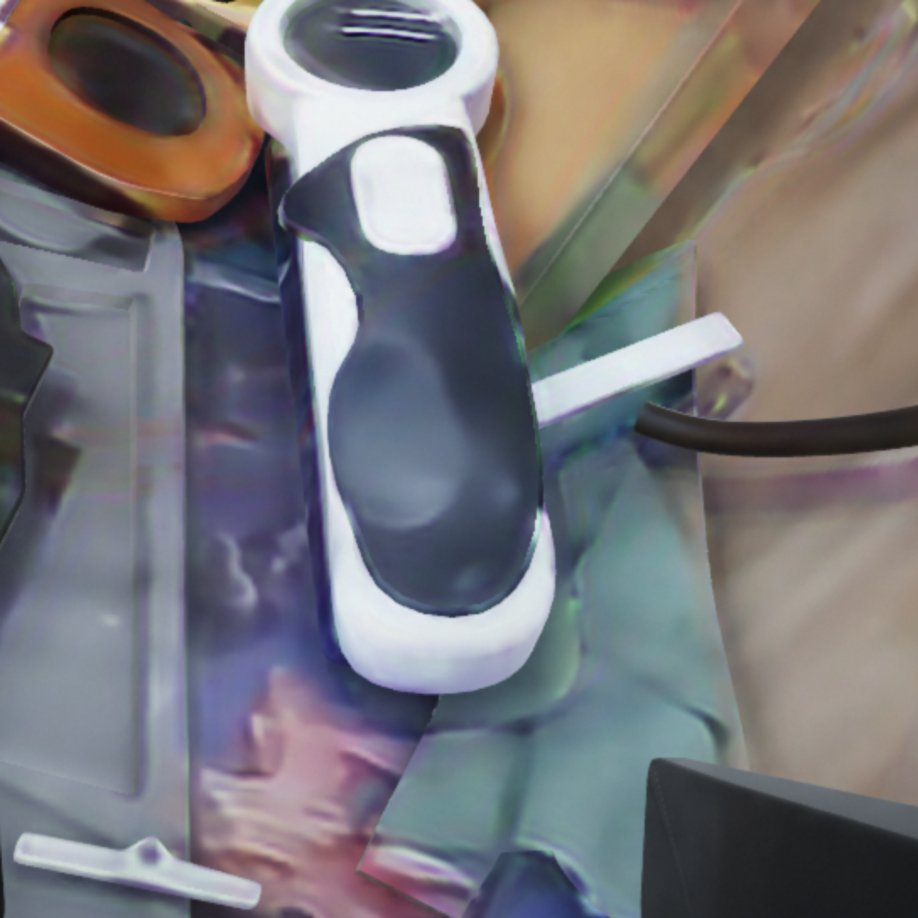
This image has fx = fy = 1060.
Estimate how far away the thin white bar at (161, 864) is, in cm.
11.6
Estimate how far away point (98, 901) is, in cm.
11.4
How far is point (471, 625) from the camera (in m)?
0.132
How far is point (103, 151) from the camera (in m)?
0.177
